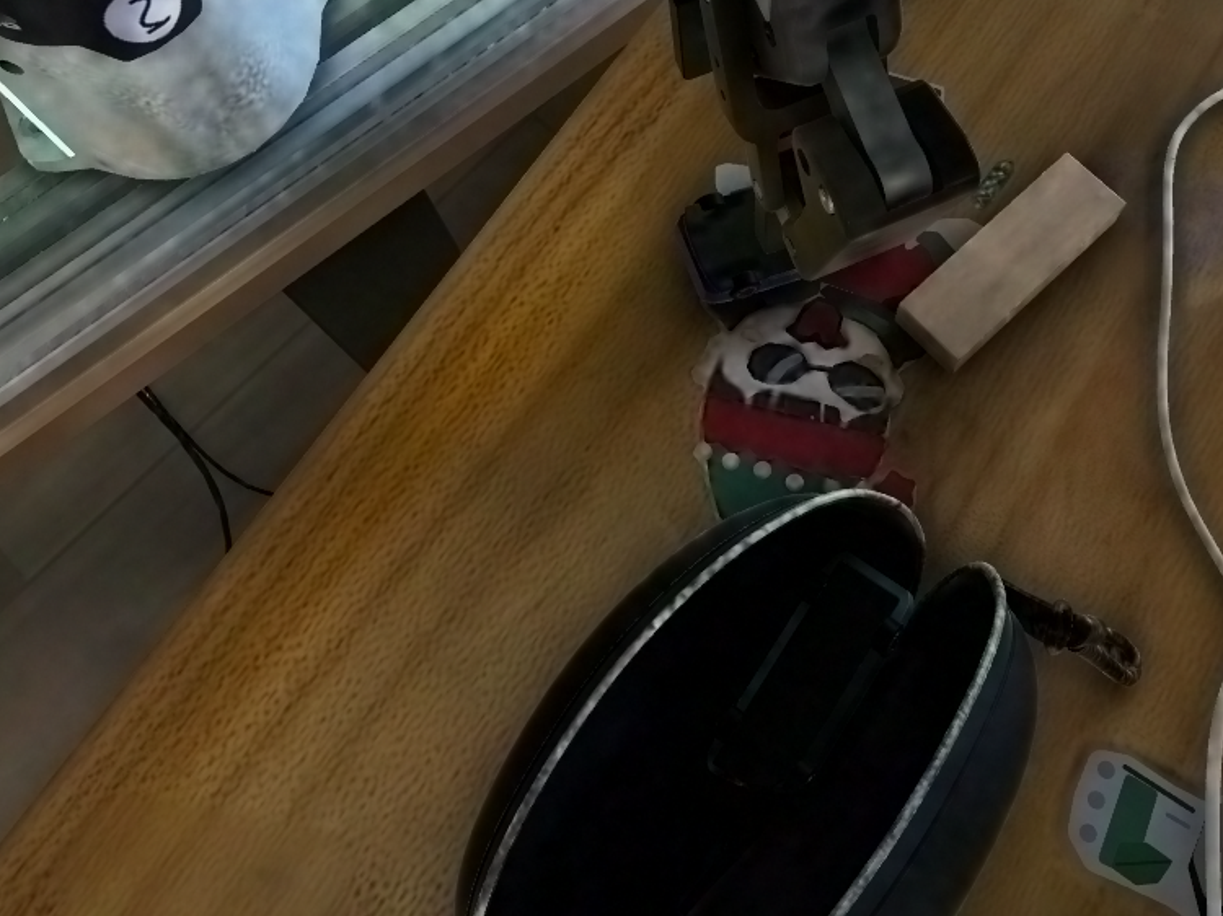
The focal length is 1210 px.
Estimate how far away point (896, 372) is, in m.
0.372
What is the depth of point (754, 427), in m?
0.368
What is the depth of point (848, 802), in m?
0.322
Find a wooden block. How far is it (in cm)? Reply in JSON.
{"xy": [995, 287], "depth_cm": 36.6}
